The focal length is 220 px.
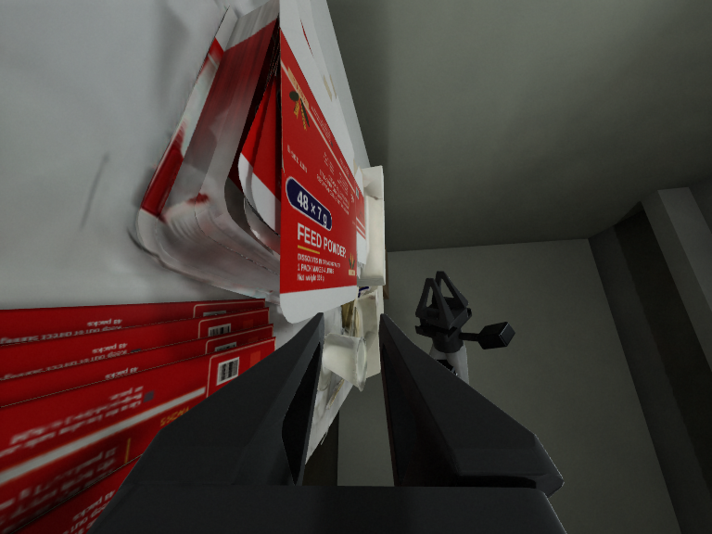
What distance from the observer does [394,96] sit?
1222 millimetres

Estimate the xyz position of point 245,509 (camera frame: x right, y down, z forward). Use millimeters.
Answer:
(-17, 36, 32)

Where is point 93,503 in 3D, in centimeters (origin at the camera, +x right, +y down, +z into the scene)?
(-12.5, 11.3, 10.3)

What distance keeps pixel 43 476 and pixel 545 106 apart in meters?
1.99

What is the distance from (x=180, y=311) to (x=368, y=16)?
1332 millimetres

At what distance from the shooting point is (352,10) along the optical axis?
0.90 meters

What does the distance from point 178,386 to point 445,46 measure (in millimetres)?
1496

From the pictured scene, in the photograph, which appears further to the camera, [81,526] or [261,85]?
[261,85]

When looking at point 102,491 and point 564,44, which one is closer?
point 102,491

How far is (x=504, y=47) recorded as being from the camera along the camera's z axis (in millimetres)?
1007

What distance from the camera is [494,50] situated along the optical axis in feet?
3.34

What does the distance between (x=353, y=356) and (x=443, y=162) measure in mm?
1771

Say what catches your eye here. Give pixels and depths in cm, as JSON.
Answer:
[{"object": "red carton", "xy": [169, 355], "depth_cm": 14.4}, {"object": "white plastic tub", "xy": [348, 354], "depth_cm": 39.3}]

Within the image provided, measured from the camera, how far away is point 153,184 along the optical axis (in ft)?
0.48

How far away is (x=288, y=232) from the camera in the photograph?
151 millimetres

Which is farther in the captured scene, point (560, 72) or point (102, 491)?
point (560, 72)

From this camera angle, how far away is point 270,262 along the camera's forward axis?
0.21 metres

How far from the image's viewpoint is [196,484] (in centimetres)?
3.4
